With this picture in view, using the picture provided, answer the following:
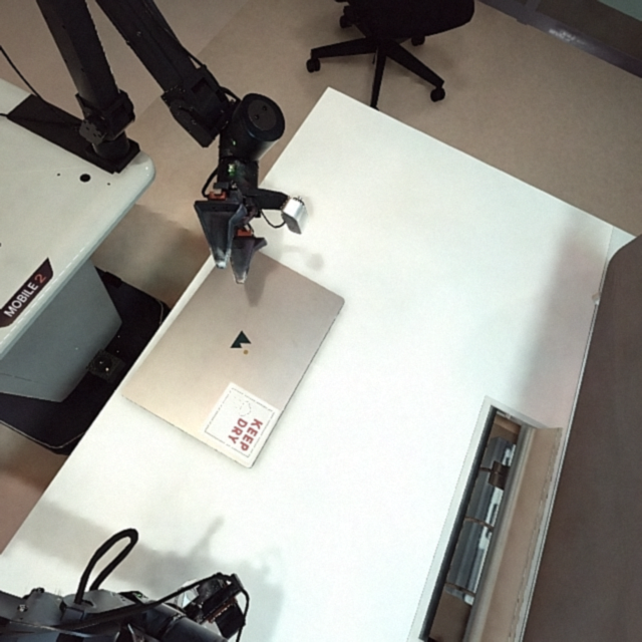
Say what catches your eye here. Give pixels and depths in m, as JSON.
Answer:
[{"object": "chair", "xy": [384, 27], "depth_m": 1.601}, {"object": "closed laptop", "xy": [201, 363], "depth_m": 0.672}]

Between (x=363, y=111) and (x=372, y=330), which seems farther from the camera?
(x=363, y=111)

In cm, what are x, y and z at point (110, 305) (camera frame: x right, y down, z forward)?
(-59.2, -4.4, 120.1)

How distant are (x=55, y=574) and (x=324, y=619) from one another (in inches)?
14.46

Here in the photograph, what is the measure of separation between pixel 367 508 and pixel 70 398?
0.972 metres

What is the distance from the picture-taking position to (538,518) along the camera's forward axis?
64.0 cm

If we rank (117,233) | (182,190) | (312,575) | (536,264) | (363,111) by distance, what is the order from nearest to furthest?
(312,575)
(536,264)
(363,111)
(117,233)
(182,190)

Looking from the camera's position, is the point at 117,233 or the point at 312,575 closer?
the point at 312,575

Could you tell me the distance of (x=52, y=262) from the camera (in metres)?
0.724

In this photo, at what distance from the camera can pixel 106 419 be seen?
64.4cm

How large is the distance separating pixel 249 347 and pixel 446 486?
1.274 feet

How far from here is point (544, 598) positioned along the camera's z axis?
1.970 feet

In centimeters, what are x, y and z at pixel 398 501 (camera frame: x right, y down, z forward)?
(12.1, 28.1, 66.5)

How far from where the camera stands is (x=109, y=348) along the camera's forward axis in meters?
1.285

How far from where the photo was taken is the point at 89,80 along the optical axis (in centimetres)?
62.2

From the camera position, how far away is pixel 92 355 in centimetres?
123.5

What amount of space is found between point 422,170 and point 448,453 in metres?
0.583

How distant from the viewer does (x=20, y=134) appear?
31.52 inches
